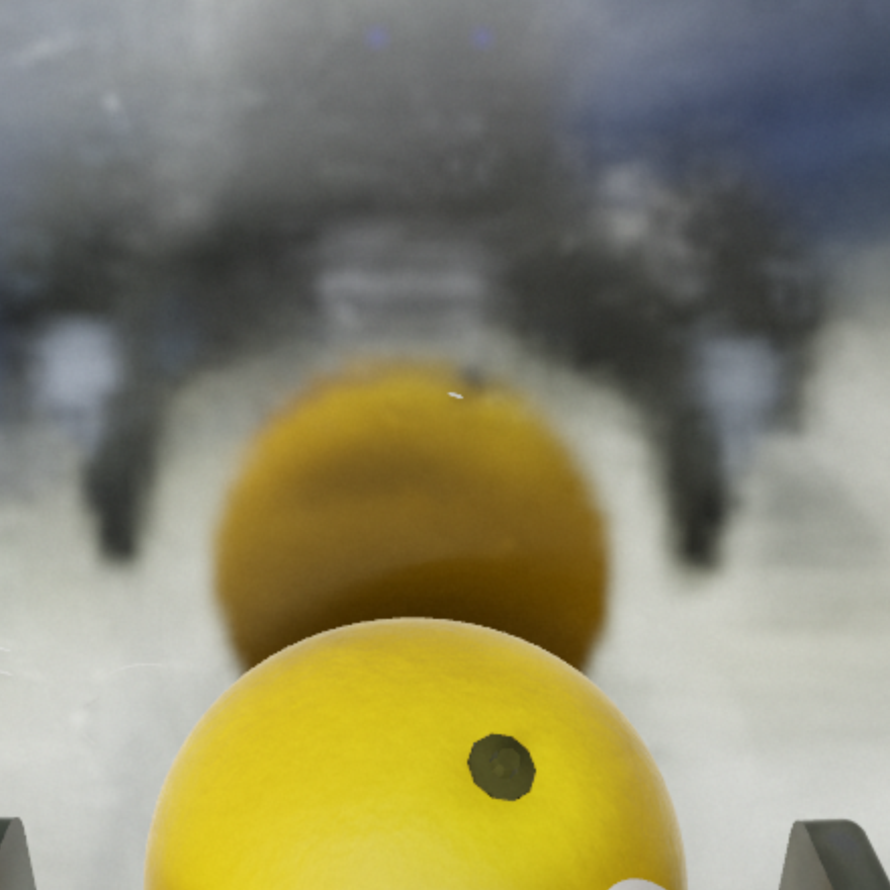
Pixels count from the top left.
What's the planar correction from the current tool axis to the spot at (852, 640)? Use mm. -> It's 59 mm to the right and 12 mm up.
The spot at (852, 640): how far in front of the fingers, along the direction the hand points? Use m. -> 0.016 m more.
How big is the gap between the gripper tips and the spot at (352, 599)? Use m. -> Something like 0.025 m.
